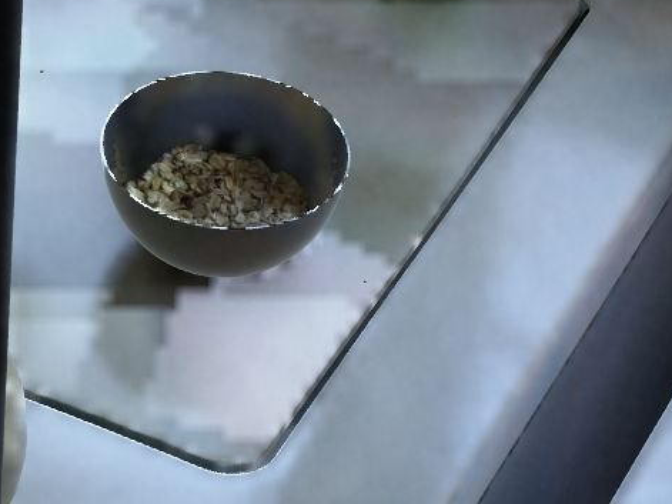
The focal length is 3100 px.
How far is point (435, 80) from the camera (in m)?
1.649
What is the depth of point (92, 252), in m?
1.517
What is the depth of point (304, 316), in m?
1.498
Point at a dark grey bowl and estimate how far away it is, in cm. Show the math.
Pixel: (277, 113)
Opposite edges: (104, 174), (348, 174)
Apparent size = 348 - 104 = 244 px
Actual size: about 12.2 cm
Distance from the camera = focal length * actual size / apparent size = 3100 * 12.2 / 244 = 155.0 cm
